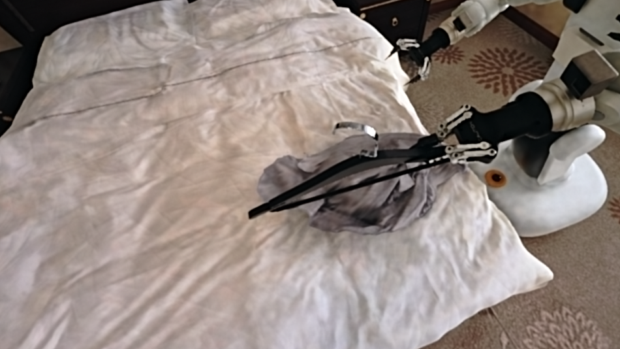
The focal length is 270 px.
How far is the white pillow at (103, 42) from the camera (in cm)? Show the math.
Actual size ~ 83.1 cm
Opposite edges: (38, 54), (193, 27)
Size in pixels = sqrt((193 - 38)**2 + (54 - 27)**2) = 157 px
Depth = focal length * actual size / size in pixels = 270 * 83.1 / 157 = 142.9 cm
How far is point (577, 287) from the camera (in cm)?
125.2
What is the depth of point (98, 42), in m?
1.51
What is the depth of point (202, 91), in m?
1.23
